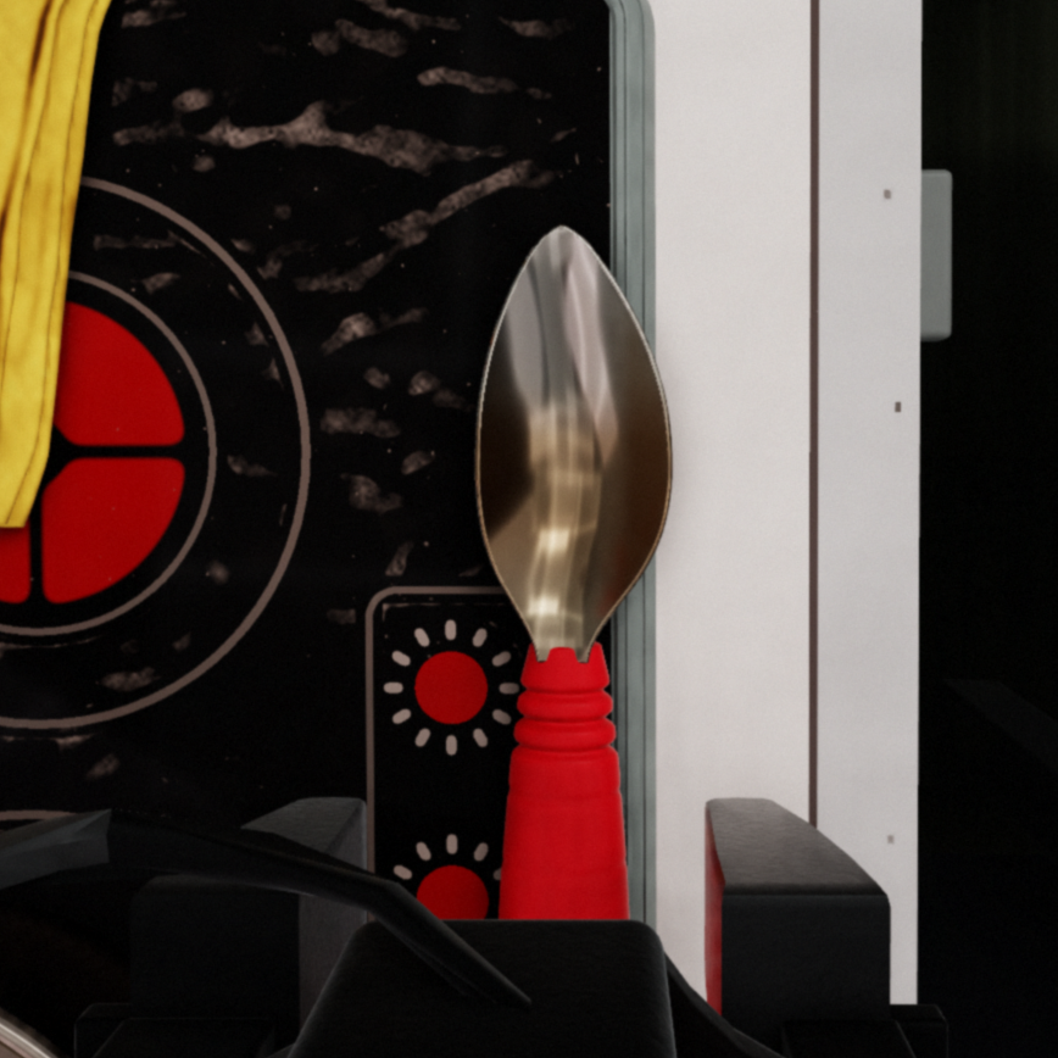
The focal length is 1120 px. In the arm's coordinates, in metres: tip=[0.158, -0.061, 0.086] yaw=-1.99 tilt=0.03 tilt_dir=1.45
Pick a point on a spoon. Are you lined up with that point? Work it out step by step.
Spoon: at (573, 519)
Where the gripper would land: (544, 839)
Offset right in the image ≈ 0.004 m
Offset up in the image ≈ 0.049 m
Image right, in the arm's axes = (cos(yaw), sin(yaw)) = (cos(-1.99), sin(-1.99)) = (-0.407, -0.913)
Image up, in the arm's axes = (-sin(yaw), cos(yaw)) = (0.913, -0.407)
Move = offset right * image right + offset up * image up = 0.004 * (-0.407, -0.913) + 0.049 * (0.913, -0.407) = (0.043, -0.024) m
New position = tip + move = (0.158, -0.061) + (0.043, -0.024) = (0.201, -0.085) m
Length of the move = sqrt(0.043^2 + (-0.024)^2) = 0.049 m
Lined up (within 0.02 m)? 0.049 >= 0.02, so no
